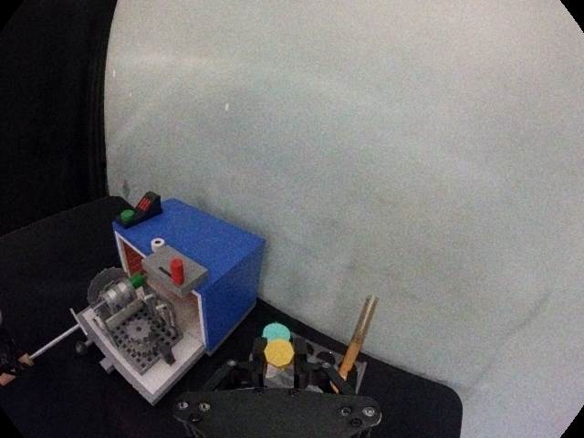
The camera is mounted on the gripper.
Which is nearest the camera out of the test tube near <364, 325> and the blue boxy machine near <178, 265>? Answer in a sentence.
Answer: I'd say the blue boxy machine.
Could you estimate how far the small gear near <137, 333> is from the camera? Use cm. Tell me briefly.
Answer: Maybe 26.1 cm.
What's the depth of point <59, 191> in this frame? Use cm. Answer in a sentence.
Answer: I'd say 64.6 cm.
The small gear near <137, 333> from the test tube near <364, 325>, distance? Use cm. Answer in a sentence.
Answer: I get 31.3 cm.
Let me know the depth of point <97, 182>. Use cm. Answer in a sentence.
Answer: The camera is 75.8 cm from point <97, 182>.
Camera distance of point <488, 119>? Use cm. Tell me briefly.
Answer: Maybe 20.3 cm.
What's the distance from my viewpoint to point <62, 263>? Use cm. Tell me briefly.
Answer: Estimated at 38.7 cm.
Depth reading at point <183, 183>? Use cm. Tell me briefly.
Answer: Roughly 51.1 cm.
